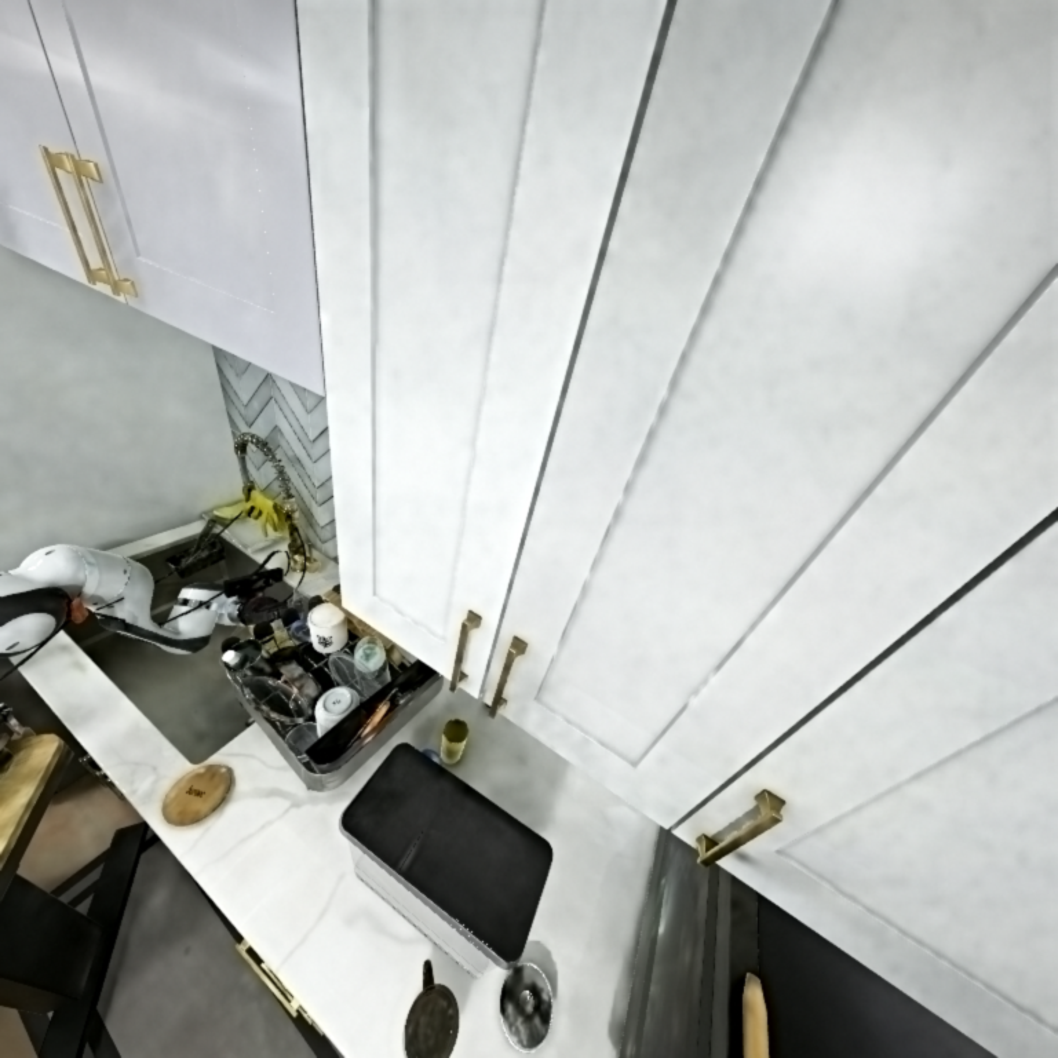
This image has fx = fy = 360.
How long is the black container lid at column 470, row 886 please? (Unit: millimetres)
about 284 millimetres
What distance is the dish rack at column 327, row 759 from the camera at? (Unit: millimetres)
about 700 millimetres
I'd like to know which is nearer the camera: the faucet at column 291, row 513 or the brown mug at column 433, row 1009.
the brown mug
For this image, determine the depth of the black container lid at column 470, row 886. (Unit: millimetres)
about 468 millimetres
